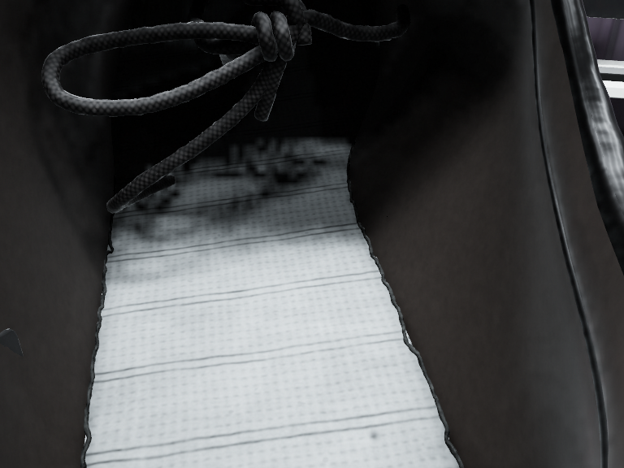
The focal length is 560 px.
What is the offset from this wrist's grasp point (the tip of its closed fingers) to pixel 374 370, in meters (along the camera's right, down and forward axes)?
(0.016, 0.005, 0.019)

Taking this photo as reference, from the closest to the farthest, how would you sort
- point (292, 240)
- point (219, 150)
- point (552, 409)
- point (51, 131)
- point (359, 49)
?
point (552, 409)
point (51, 131)
point (292, 240)
point (219, 150)
point (359, 49)

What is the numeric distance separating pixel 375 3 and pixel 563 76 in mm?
144

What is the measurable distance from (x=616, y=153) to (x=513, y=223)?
2.6 centimetres

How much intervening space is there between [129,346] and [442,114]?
7.3 centimetres

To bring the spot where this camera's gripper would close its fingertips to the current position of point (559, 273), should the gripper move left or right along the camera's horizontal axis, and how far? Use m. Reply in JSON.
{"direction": "right", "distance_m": 0.033}

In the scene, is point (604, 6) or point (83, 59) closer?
point (83, 59)

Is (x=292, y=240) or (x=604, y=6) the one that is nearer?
(x=292, y=240)

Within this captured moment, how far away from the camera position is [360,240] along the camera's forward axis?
120 millimetres

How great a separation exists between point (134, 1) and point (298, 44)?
0.137 meters

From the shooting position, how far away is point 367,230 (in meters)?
0.121

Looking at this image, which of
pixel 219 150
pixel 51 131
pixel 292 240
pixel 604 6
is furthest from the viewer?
pixel 604 6

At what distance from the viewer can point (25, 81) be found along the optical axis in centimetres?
8.7

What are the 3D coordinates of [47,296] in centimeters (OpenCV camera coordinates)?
(-4.2, 1.0, 8.9)

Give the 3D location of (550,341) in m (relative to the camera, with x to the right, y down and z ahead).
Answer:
(0.028, 0.013, 0.066)

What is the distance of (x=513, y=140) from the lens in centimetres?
8.6

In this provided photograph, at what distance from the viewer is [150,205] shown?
0.134 metres

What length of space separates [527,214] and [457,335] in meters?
0.025

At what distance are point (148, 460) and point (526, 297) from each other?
0.061 meters

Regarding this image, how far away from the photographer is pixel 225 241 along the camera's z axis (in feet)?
0.401

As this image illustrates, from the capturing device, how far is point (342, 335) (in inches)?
4.05

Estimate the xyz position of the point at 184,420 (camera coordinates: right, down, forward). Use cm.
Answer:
(-2.1, 3.0, 9.1)

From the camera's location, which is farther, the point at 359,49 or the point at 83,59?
the point at 359,49

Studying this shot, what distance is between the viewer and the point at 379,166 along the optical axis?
0.410 ft

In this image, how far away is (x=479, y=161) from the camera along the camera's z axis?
95mm

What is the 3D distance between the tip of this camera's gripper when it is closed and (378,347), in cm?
2.8

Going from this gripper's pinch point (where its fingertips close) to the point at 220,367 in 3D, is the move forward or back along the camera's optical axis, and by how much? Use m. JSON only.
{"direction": "forward", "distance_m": 0.019}
